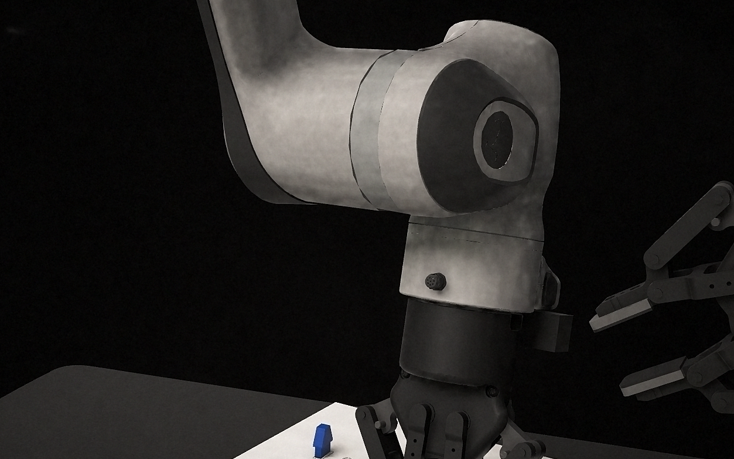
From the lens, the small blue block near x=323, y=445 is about 101.6 centimeters away.
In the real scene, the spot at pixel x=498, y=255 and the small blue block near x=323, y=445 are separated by 37.0 centimeters, point to point.
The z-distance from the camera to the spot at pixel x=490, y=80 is 64.9 centimeters.
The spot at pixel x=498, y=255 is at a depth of 71.1 centimeters.
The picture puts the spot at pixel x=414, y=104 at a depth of 62.9 centimeters.
